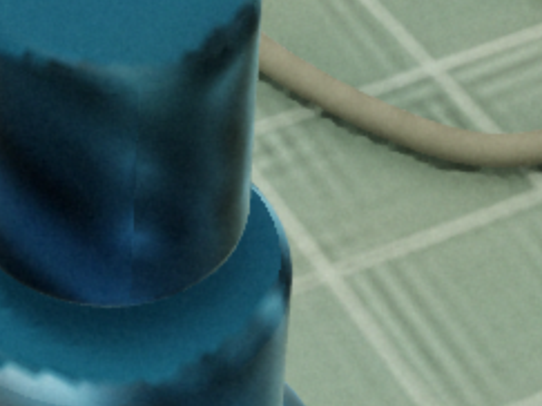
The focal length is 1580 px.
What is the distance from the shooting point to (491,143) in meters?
0.302

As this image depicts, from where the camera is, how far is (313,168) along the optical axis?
303 millimetres

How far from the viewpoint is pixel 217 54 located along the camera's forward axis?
8.9 cm

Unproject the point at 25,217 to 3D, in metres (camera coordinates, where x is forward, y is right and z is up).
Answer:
(0.095, -0.015, -0.001)

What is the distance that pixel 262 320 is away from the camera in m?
0.106

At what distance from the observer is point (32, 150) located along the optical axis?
91 millimetres

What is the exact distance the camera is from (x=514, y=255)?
0.293 metres

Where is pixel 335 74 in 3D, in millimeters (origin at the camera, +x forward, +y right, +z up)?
(322, 13, 26)

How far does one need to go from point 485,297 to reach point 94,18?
0.203m

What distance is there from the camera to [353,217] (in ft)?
0.969

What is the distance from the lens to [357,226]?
0.964ft

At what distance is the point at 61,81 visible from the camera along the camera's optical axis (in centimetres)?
8.7

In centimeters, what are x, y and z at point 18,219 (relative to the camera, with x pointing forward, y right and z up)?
(9.6, -1.5, -0.1)
